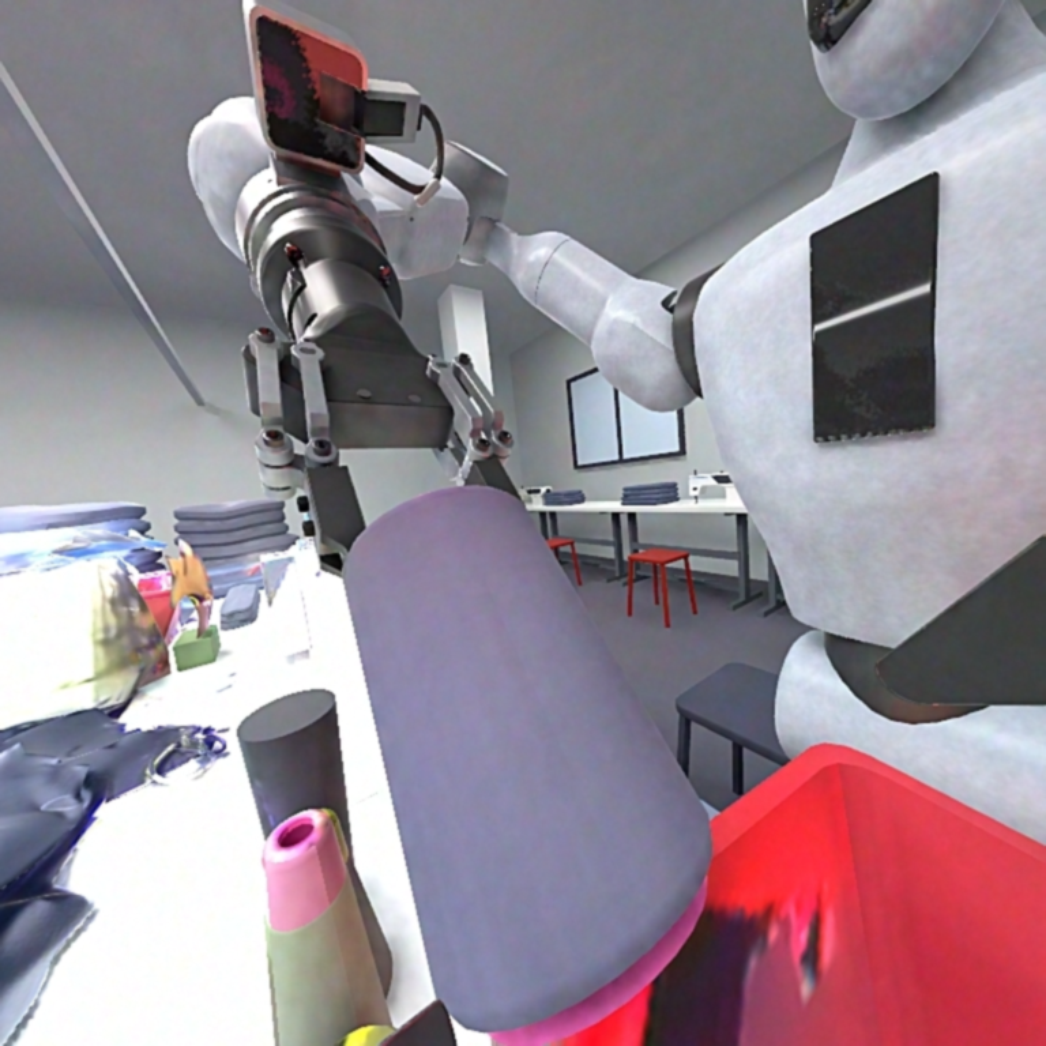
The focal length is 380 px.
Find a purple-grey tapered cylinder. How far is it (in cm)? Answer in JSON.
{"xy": [545, 726], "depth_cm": 7.3}
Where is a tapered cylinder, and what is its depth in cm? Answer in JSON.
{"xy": [300, 922], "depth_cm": 15.2}
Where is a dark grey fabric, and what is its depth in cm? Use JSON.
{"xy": [134, 755], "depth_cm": 47.1}
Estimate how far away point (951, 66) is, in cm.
25.3
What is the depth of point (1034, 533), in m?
0.216
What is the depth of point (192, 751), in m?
0.481
